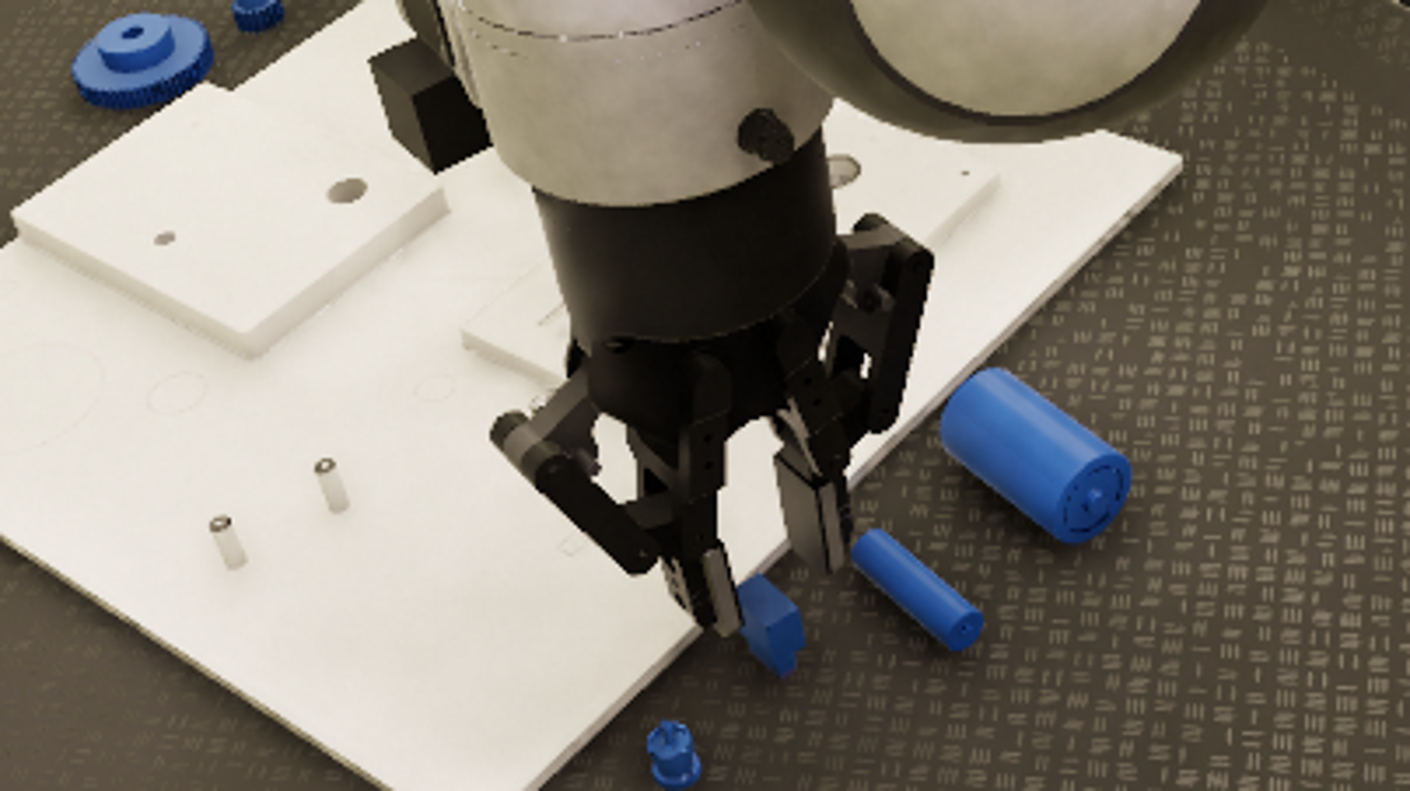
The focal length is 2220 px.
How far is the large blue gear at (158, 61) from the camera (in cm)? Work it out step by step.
Physical span ≈ 6.5 cm
Opposite edges: (74, 61), (213, 61)
Span in pixels = 213 - 74 = 139 px
Depth = focal length × physical span / span in pixels = 2220 × 6.5 / 139 = 103.8 cm
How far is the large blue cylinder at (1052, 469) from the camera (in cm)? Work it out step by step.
Physical span ≈ 6.5 cm
Opposite edges: (954, 395), (1115, 516)
Span in pixels = √((1115 - 954)² + (516 - 395)²) = 201 px
Depth = focal length × physical span / span in pixels = 2220 × 6.5 / 201 = 71.8 cm
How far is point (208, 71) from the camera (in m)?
0.991
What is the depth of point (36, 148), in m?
0.968
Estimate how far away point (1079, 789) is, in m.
0.641
